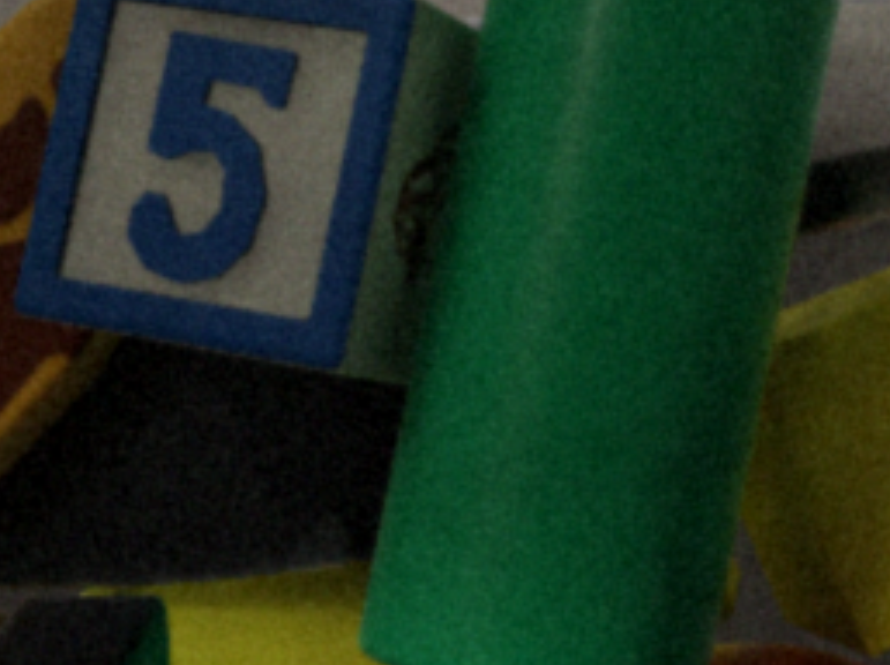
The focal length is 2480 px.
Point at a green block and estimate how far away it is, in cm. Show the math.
Location: (559, 348)
Edge pixels: (429, 279), (771, 347)
Apparent size = √((771 - 429)² + (347 - 279)²) = 349 px
True size ≈ 2.8 cm
Depth = focal length · true size / apparent size = 2480 · 2.8 / 349 = 19.9 cm
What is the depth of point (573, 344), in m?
0.187
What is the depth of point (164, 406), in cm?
22.7
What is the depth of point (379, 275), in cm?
19.3
